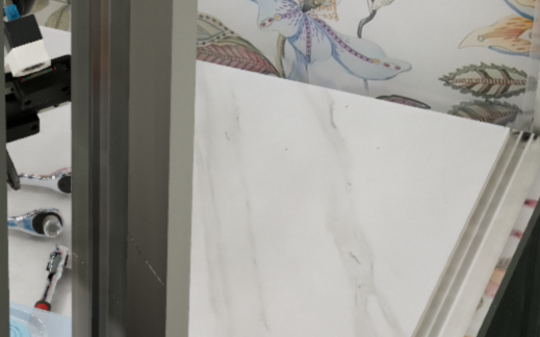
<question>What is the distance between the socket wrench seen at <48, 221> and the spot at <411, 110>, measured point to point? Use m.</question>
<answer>0.43 m.</answer>
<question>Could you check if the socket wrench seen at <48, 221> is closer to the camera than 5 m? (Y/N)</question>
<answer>Y.</answer>
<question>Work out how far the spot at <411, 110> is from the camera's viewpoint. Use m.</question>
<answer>2.61 m.</answer>
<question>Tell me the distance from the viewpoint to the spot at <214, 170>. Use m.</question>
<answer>2.51 m.</answer>
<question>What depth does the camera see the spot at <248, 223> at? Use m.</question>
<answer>2.44 m.</answer>
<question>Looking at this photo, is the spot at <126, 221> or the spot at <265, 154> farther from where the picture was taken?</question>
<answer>The spot at <265, 154>.</answer>
